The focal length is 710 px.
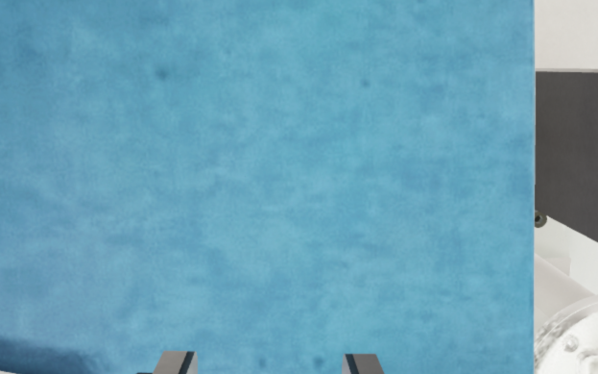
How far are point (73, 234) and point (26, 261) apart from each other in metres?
0.032

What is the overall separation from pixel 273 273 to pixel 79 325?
0.117m

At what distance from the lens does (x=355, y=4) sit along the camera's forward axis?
389 millimetres

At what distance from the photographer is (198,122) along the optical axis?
39.6 centimetres

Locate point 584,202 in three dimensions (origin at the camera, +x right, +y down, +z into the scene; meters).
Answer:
(0.249, 0.013, 0.626)

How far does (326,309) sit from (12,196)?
0.625 ft

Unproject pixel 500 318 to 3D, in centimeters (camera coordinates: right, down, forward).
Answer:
(12.0, 7.8, 42.4)

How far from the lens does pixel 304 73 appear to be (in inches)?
15.52

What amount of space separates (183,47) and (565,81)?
41.2cm

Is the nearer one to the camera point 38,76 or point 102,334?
point 38,76

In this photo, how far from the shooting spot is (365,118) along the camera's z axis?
400 millimetres

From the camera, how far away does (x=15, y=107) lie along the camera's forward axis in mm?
389

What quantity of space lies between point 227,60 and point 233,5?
0.029 meters

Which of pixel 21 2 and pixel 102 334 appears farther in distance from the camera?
pixel 102 334

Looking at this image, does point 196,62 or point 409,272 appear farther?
point 409,272

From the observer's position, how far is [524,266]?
0.420m

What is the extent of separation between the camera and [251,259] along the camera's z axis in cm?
41.0

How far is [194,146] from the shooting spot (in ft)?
1.305

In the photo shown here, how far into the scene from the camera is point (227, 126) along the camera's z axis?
397 millimetres

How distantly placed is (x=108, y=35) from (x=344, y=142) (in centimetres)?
14.2

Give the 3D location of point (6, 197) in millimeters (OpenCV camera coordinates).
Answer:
(-165, 6, 397)
